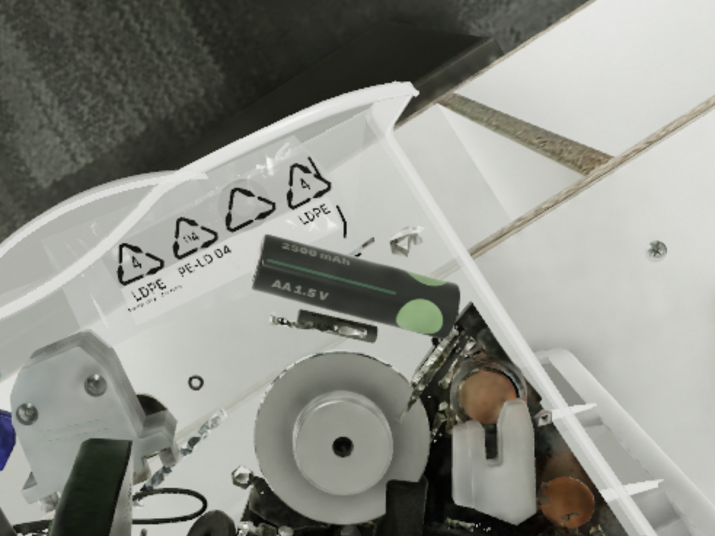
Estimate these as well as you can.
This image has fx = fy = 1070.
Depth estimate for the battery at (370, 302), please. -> The battery at (370, 302) lies at roughly 259 mm from the camera.
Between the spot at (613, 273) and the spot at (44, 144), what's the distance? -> The distance from the spot at (613, 273) to the spot at (44, 144) is 863 mm.
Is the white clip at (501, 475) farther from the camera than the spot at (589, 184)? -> no
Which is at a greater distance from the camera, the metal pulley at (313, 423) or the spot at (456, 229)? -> Between the metal pulley at (313, 423) and the spot at (456, 229), the greater distance from the camera belongs to the spot at (456, 229).
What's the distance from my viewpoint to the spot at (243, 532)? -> The z-distance from the camera to the spot at (243, 532) is 272 mm.
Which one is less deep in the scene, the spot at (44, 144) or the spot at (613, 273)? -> For the spot at (44, 144) versus the spot at (613, 273), closer to the camera is the spot at (613, 273).
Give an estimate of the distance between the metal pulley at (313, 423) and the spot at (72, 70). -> Straight-line distance, the metal pulley at (313, 423) to the spot at (72, 70): 938 mm.
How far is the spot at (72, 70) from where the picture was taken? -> The distance between the camera and the spot at (72, 70) comes out to 1118 mm.
